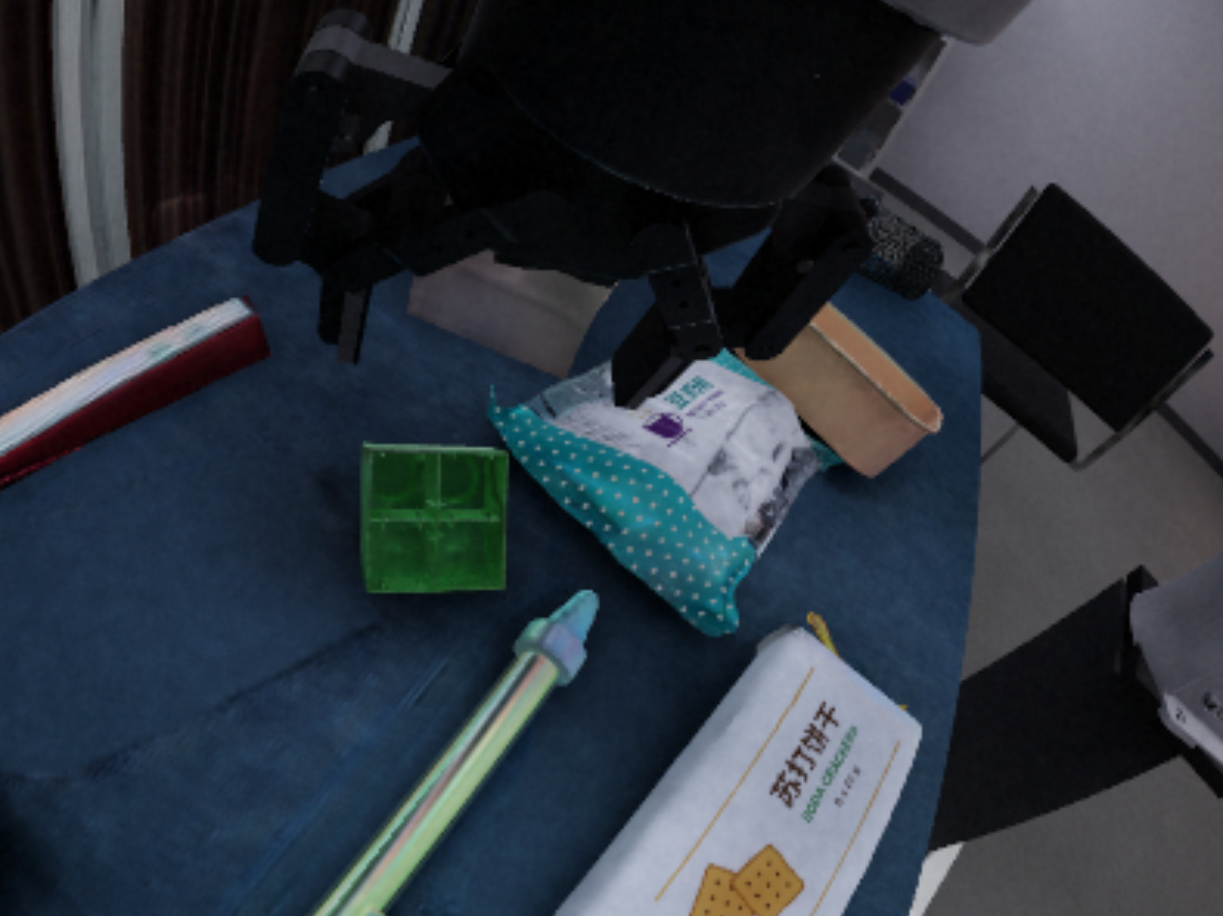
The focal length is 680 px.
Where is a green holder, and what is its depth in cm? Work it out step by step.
Pixel: (411, 538)
Endpoints: (434, 447), (434, 592)
Size in the image = 592 − 447 = 145 px
Real size ≈ 6.4 cm
Distance = focal length × real size ÷ size in the image = 680 × 6.4 ÷ 145 = 30.0 cm
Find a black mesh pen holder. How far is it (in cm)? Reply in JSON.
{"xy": [929, 271], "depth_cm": 69.0}
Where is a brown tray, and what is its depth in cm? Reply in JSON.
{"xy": [858, 414], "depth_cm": 42.5}
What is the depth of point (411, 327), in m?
0.41
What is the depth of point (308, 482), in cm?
31.0
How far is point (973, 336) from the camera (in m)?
0.75
